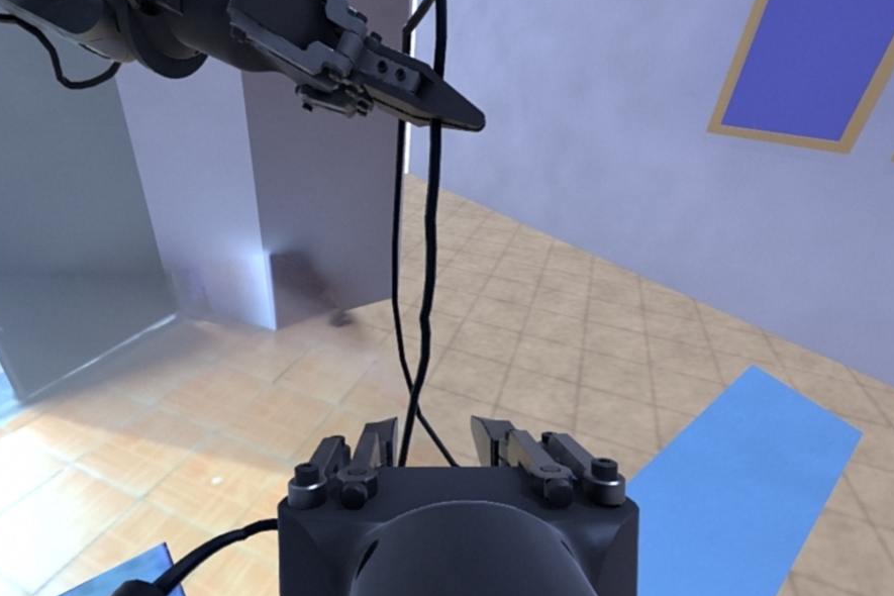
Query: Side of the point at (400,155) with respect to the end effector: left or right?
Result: Left
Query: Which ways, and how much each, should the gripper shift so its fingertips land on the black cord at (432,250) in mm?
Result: 1 millimeter to the left, 90 millimeters up, 9 millimeters forward
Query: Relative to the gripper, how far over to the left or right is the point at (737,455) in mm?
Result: 232 millimeters to the right
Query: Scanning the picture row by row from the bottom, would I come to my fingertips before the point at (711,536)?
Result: No
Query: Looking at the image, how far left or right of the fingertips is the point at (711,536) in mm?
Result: 172 millimeters to the right
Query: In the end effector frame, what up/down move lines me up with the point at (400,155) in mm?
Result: 181 millimeters up
